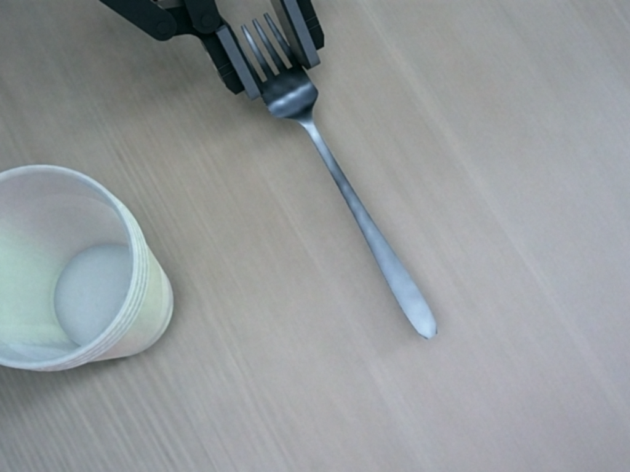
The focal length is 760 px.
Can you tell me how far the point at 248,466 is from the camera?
35.9 cm

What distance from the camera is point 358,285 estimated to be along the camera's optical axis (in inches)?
14.69

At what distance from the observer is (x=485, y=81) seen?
39.0 cm

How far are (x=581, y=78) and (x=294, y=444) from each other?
235 mm

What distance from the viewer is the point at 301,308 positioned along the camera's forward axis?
0.372 metres

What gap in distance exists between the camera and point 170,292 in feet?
1.195

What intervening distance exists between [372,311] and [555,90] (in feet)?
0.486

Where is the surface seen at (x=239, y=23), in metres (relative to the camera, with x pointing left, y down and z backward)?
(0.040, -0.112, -0.399)

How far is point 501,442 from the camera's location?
359mm

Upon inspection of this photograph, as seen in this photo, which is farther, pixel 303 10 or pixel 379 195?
pixel 379 195

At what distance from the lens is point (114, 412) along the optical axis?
36.5 cm

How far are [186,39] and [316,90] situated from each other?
0.087 meters

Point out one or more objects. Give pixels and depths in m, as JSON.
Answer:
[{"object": "silver fork", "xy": [290, 85], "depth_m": 0.359}]

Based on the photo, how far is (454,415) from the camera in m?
0.361

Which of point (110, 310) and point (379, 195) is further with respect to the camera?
point (379, 195)

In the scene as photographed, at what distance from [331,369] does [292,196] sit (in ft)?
0.288

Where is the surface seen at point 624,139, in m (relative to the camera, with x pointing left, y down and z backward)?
(-0.157, -0.049, -0.383)

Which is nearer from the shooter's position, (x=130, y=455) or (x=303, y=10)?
(x=303, y=10)
